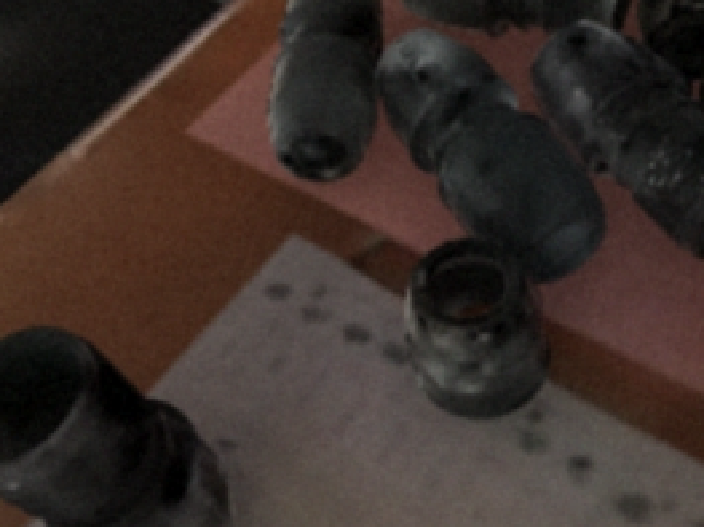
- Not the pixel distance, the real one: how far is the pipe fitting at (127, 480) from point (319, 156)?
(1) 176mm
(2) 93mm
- 1
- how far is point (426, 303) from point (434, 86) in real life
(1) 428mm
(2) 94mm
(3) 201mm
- 2
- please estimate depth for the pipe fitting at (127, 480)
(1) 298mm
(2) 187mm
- 2
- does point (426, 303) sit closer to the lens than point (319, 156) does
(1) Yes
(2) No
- 1
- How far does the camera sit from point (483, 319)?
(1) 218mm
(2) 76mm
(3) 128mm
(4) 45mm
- 1
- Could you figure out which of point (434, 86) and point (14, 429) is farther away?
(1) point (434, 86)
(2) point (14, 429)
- 1
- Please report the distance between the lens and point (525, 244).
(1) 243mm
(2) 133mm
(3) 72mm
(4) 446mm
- 1
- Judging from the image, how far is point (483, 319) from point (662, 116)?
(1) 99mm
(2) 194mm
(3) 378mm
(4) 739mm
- 1
